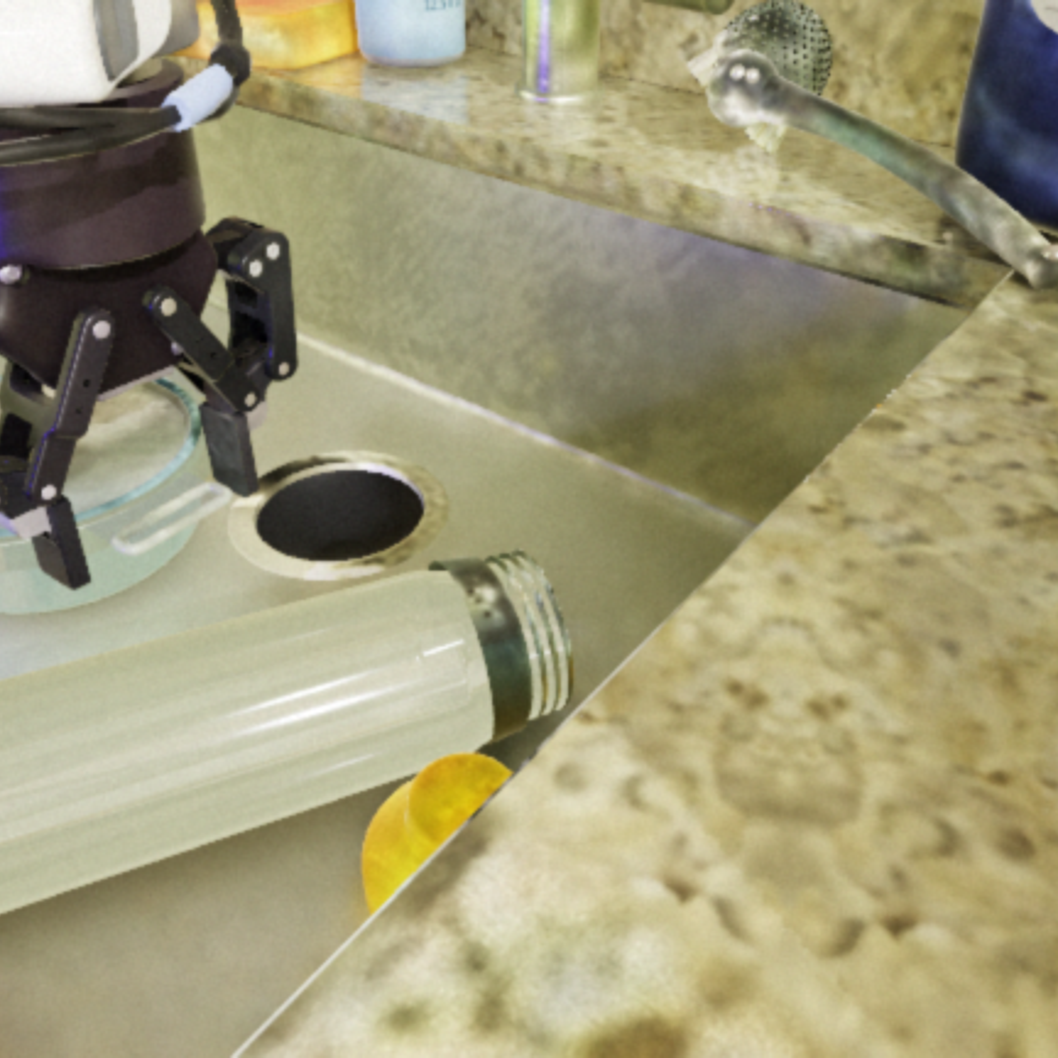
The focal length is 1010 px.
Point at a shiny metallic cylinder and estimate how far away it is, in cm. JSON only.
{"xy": [576, 35], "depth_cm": 48.9}
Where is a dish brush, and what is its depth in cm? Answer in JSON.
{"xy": [782, 74], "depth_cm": 42.0}
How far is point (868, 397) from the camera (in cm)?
41.4
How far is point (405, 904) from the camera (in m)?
0.152
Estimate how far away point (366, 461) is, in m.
0.527
